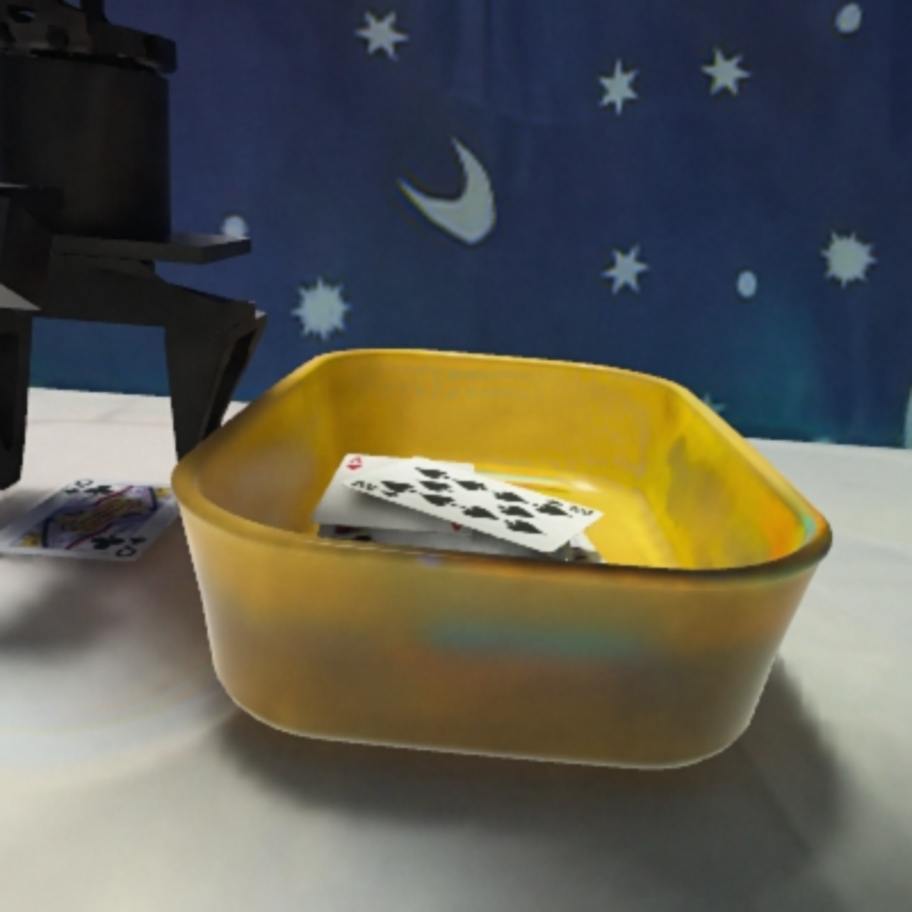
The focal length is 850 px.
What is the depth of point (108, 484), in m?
0.38
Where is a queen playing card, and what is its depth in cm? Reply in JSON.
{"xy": [76, 525], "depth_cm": 32.8}
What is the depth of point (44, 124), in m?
0.27
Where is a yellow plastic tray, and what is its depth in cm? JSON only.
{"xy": [676, 623], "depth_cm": 17.7}
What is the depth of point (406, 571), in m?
0.17
